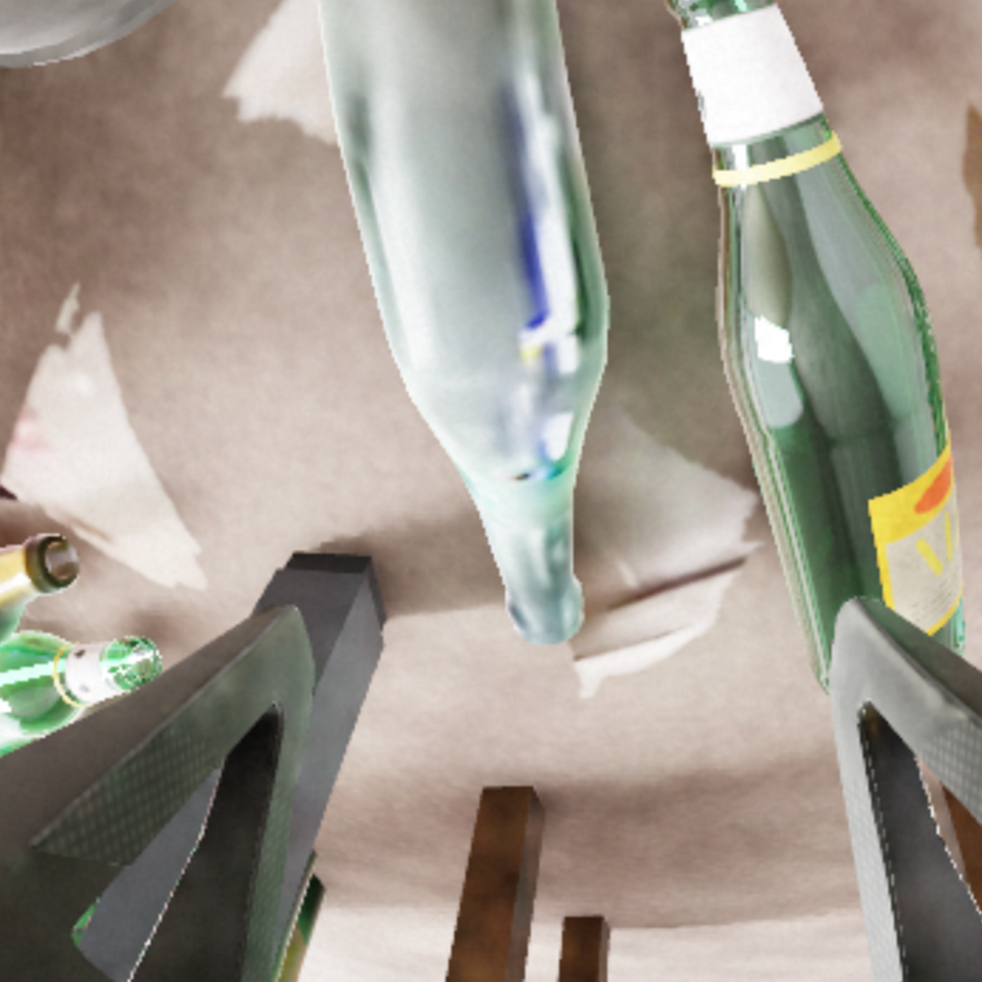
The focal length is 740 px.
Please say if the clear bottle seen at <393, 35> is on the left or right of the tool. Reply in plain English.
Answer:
To bring the tool in line with the clear bottle seen at <393, 35>, nudge it left.
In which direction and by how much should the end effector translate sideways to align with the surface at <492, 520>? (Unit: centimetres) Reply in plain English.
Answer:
The lateral move that lines the hand up with the surface at <492, 520> is 2.4 centimetres left.
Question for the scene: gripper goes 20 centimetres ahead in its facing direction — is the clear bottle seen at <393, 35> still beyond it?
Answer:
No
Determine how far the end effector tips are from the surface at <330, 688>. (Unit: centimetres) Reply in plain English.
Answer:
The surface at <330, 688> is located 18.8 centimetres from the end effector's fingertips.
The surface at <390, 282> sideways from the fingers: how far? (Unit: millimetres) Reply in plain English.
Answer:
The left-right offset of the surface at <390, 282> with respect to the end effector is 48 millimetres left.
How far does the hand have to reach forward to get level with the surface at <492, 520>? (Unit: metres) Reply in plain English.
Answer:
Along where the gripper points, the separation between its tips and the surface at <492, 520> is 0.120 metres.
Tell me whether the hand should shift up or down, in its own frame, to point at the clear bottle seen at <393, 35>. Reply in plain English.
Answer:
In the gripper frame, the vertical direction toward the clear bottle seen at <393, 35> is up.
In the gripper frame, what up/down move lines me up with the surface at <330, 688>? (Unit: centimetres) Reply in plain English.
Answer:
The TCP, moving up or down in gripper coordinates to center on the surface at <330, 688>, needs to go 13.2 centimetres down.
